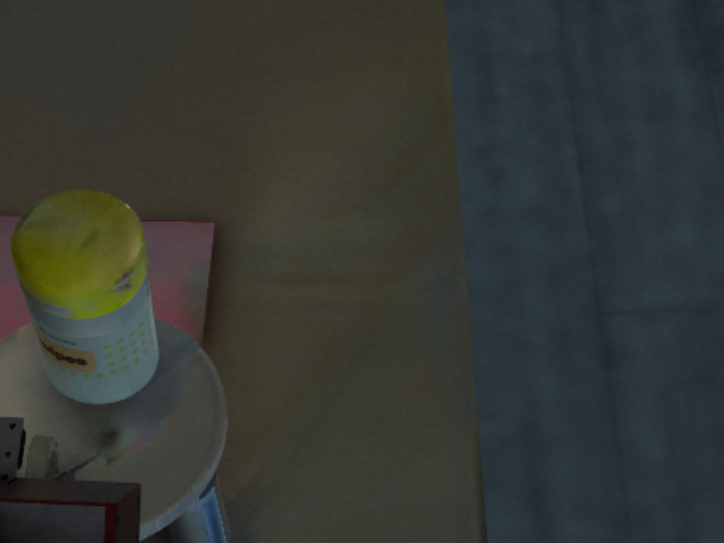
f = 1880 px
[INFO] measured depth of the container at (105,355): 119.3 cm
[INFO] pixel (54,215) z-depth: 117.3 cm
[INFO] pixel (171,416) distance to camera: 122.9 cm
